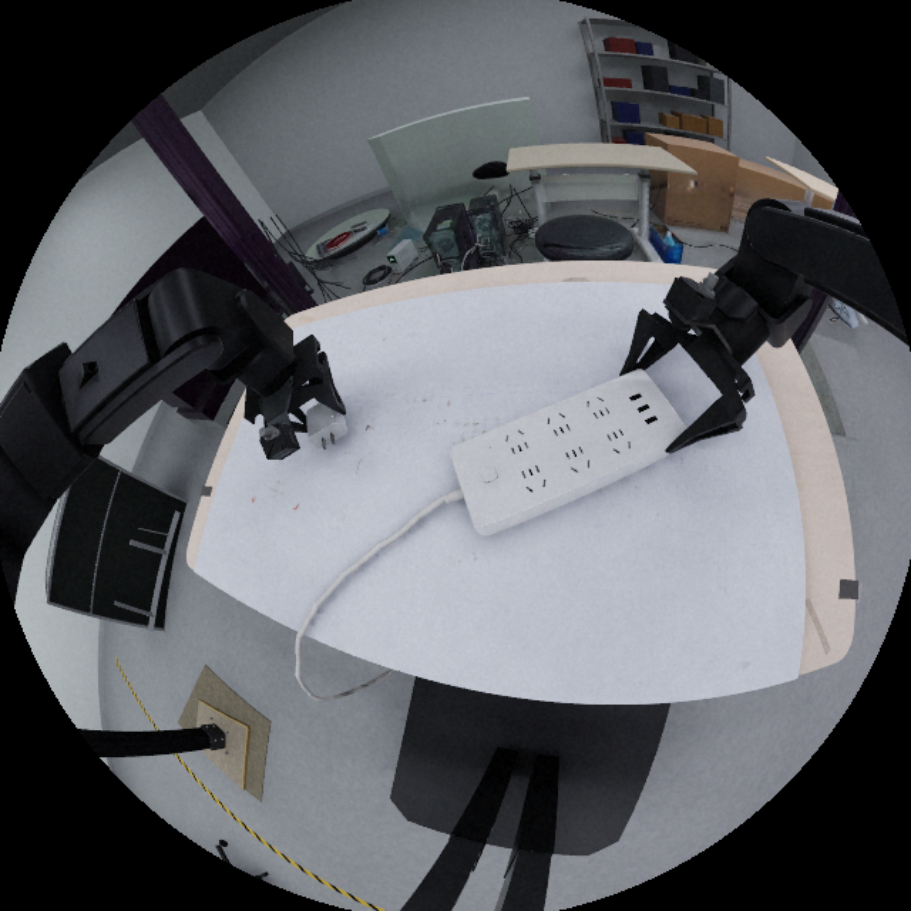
Width across the white power strip at 621,427, please. (Unit: centimetres) Answer: 8.9
The computer at 480,224 vs the white power strip cord, which is nearer the lens? Answer: white power strip cord
